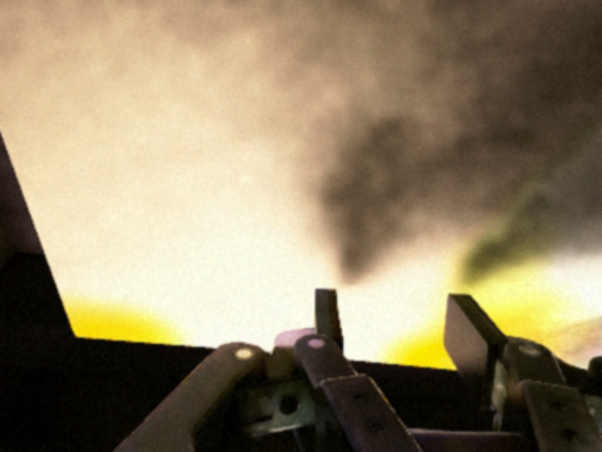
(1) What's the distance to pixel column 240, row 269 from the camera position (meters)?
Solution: 0.189m
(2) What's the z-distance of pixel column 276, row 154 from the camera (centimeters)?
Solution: 15.7cm
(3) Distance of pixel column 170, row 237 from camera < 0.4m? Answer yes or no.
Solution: yes
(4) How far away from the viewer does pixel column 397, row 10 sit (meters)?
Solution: 0.128m
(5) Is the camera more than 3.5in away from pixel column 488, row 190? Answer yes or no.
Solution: yes
